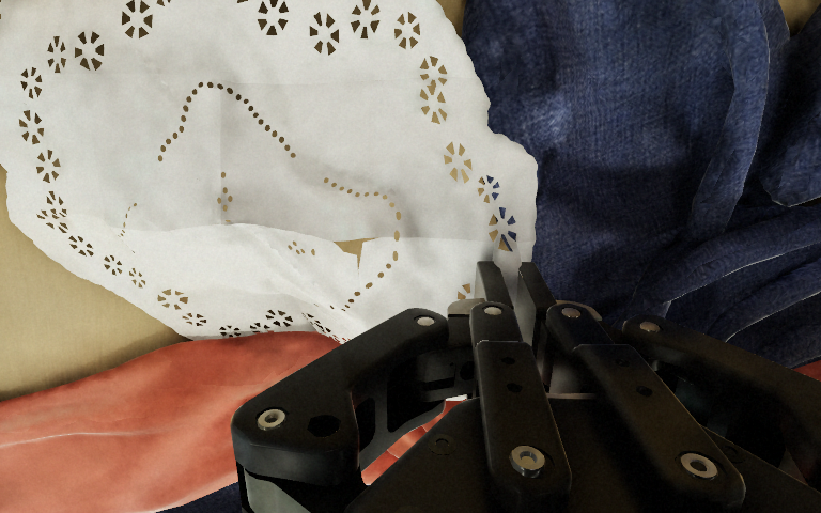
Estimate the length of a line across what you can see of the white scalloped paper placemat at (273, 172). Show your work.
Real size ≈ 21.3 cm
Edge pixels: (7, 172), (536, 172)
Apparent size = 536 − 7 = 529 px
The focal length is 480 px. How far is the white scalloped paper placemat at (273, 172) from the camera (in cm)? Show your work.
Distance = focal length × real size / apparent size = 480 × 21.3 / 529 = 19.3 cm
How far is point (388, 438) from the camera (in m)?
0.12
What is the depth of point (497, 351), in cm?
10.1
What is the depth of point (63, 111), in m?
0.19
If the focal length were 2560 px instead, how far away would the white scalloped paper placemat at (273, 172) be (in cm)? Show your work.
Distance = focal length × real size / apparent size = 2560 × 21.3 / 529 = 103.1 cm
